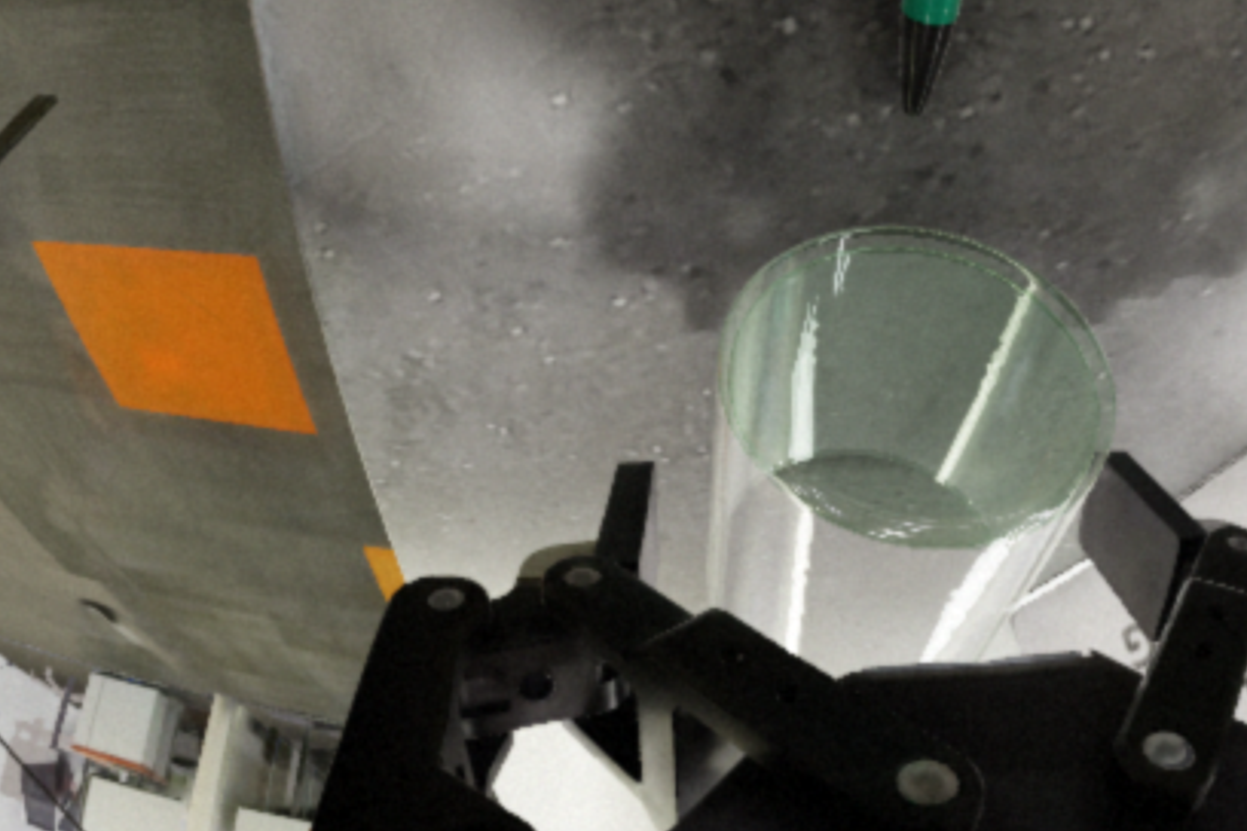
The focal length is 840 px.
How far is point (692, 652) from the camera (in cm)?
8.8
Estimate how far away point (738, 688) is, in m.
0.082
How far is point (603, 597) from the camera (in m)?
0.106
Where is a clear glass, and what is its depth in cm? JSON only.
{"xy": [872, 523], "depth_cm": 12.8}
